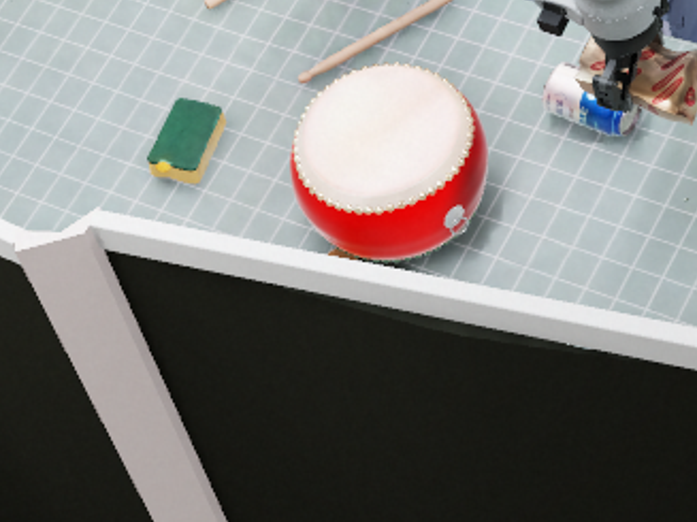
The estimated distance from the wooden drumstick at pixel <412, 18> to the snack packet at pixel <670, 86> is 0.5 m.
The photo places the red drum at pixel <427, 165> at a depth of 2.6 m.
Between the wooden drumstick at pixel <412, 18> and the snack packet at pixel <670, 86>, the one closer to the camera is the snack packet.
In this image, the depth of the point at <126, 47> is roughly 2.9 m.
The depth of the point at <538, 288> exceeds that of the point at <386, 510> by 0.9 m.
The estimated depth of the point at <359, 235> from the camera is 2.6 m.
The point at <120, 177> is at a depth of 2.8 m.
